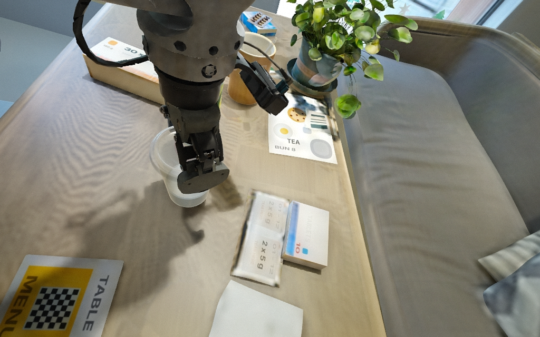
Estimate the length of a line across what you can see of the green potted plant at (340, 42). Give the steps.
Physical size: about 24.1 cm
Endpoints: (301, 46), (411, 37)
Size in the image = sqrt((411 - 301)^2 + (46 - 37)^2) = 110 px
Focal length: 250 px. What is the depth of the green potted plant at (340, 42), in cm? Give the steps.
Depth = focal length * physical size / size in the image = 250 * 24.1 / 110 = 54.8 cm
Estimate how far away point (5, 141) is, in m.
0.385
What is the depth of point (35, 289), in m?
0.293
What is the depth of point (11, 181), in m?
0.354
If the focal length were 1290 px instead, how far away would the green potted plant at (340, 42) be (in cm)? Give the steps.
Depth = focal length * physical size / size in the image = 1290 * 24.1 / 110 = 282.6 cm
